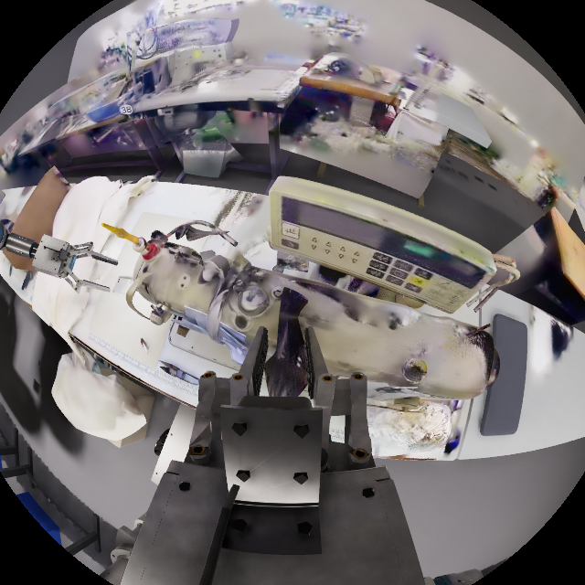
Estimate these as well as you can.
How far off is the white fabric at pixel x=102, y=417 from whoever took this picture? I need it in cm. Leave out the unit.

72.3

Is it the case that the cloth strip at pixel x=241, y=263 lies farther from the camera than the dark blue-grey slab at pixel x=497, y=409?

No

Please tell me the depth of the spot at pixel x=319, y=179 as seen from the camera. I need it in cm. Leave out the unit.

158.3

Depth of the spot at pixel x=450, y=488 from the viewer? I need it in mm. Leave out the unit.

883

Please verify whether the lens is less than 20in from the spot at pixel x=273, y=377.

Yes

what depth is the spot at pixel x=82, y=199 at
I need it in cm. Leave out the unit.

55.6

